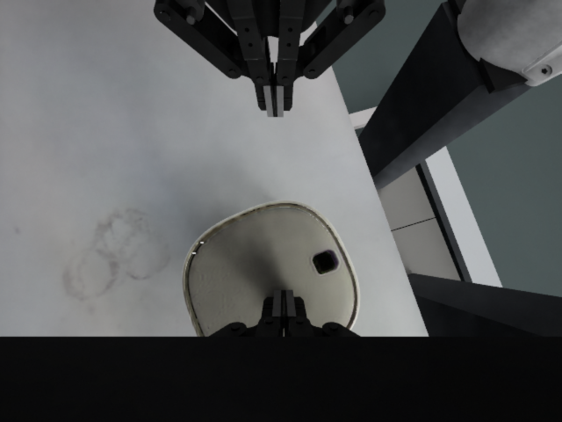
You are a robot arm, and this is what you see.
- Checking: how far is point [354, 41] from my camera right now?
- Roughly 6.1 inches from the viewpoint.
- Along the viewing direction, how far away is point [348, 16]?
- Somewhere near 5.6 inches.
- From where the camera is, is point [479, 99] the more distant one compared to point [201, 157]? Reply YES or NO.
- YES.
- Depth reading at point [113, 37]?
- Roughly 15.5 inches from the viewpoint.
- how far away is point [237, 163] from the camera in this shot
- 14.2 inches, roughly.
